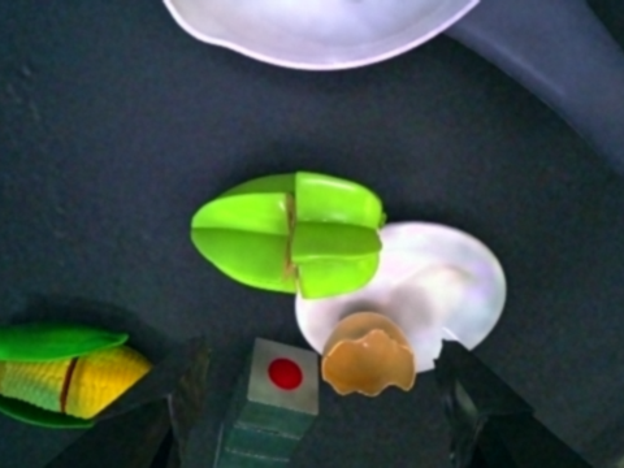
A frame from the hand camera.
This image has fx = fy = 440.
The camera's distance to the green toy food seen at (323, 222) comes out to 6.2 inches.
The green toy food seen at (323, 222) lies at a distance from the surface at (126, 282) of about 4.6 inches.
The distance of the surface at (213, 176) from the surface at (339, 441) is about 8.3 inches.
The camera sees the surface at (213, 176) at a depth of 7.3 inches.
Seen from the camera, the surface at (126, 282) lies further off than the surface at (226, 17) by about 3.4 inches.
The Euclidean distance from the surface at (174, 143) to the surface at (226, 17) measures 2.4 inches.
